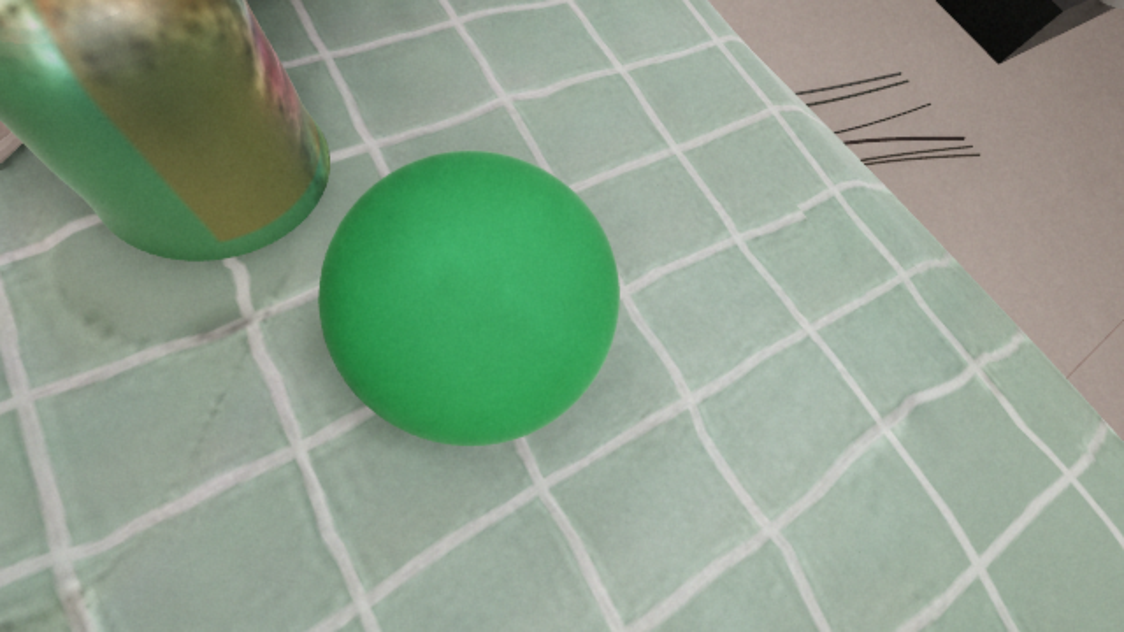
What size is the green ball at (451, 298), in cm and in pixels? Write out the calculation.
True size ≈ 5.6 cm
Endpoints: (318, 298), (619, 298)
Size in the image = 619 − 318 = 301 px
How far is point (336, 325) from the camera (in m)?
0.09
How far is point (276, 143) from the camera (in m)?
0.12
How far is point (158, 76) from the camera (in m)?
0.09
